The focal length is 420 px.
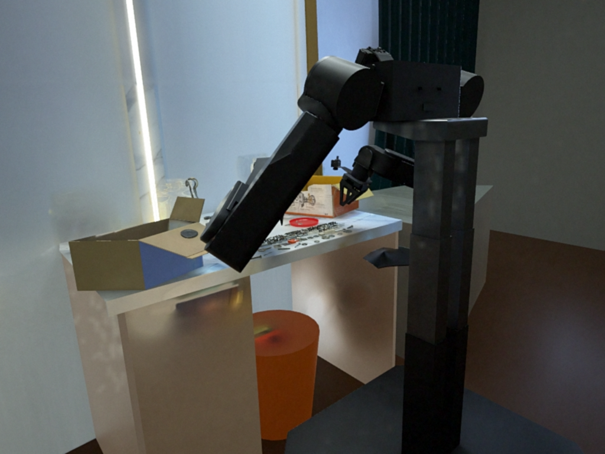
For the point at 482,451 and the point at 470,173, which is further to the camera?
the point at 482,451

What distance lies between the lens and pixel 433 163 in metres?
0.857

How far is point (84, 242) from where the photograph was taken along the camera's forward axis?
92.0cm

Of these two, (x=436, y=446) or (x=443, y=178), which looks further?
(x=436, y=446)

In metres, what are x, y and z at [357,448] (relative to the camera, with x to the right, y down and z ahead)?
(0.145, 0.587, 1.112)

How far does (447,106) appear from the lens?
965 mm

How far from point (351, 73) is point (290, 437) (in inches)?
37.56

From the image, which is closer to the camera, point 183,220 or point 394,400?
point 183,220

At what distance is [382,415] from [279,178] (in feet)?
2.708

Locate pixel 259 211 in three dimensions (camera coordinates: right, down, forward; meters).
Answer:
(-0.083, -0.030, 0.801)

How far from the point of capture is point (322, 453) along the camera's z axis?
3.610 ft

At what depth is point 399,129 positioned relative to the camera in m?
0.893

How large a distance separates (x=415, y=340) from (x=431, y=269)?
7.29 inches

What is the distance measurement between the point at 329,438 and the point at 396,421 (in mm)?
207

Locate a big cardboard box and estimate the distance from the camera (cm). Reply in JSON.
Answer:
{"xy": [154, 254], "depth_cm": 95.5}

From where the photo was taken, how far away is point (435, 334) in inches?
36.78

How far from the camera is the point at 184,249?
0.924 metres

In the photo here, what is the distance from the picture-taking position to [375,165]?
49.61 inches
